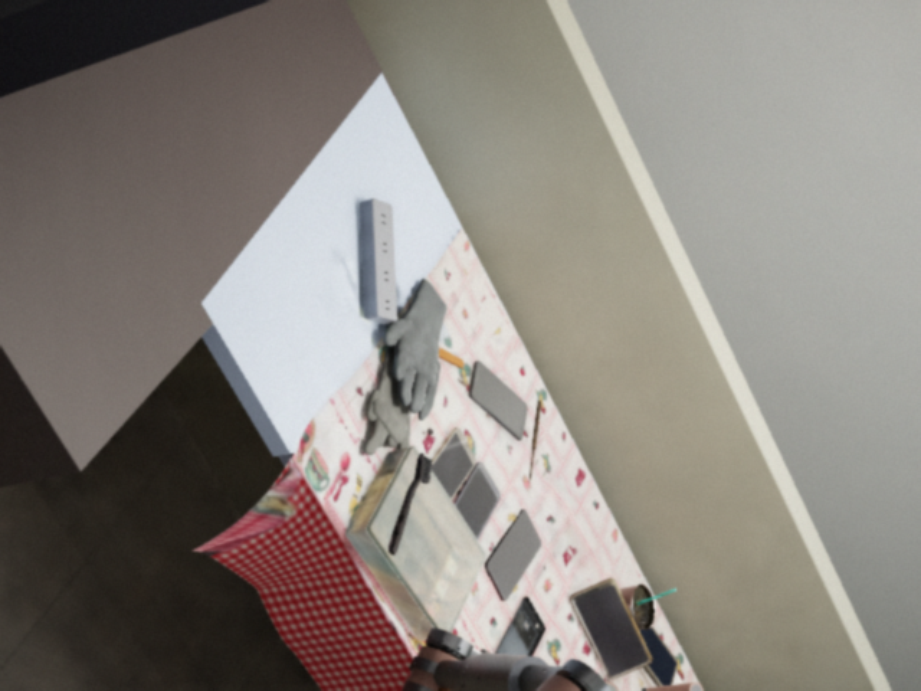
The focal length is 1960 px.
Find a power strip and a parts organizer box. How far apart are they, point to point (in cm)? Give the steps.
Power strip: pixel (380, 308), depth ≈ 299.9 cm
Parts organizer box: pixel (441, 592), depth ≈ 295.7 cm
Offset across the image ≈ 43.8 cm
Depth offset = 299.9 - 295.7 = 4.2 cm
Straight-line distance = √(offset across the image² + depth offset²) = √(43.8² + 4.2²) = 44.0 cm
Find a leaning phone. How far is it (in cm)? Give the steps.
Location: (595, 609)
Edge pixels: (588, 639), (633, 618)
Size in pixels = √((633 - 588)² + (639 - 618)²) = 50 px
Real size ≈ 8.4 cm
Depth = focal length · real size / size in pixels = 1960 · 8.4 / 50 = 329.3 cm
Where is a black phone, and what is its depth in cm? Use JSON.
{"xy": [501, 560], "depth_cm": 318.5}
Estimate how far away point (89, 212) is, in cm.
255.7
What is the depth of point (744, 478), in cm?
336.2
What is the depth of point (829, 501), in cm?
456.3
